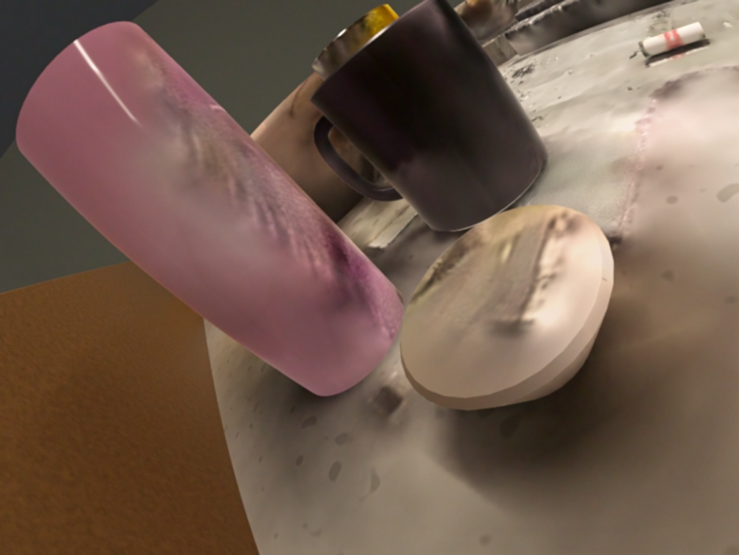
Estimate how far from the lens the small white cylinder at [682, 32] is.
10.9 cm, roughly.
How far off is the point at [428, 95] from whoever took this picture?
It's 12.6 cm away.
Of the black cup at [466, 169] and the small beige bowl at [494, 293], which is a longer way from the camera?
The black cup, it's more distant.
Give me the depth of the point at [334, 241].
About 14.3 cm.
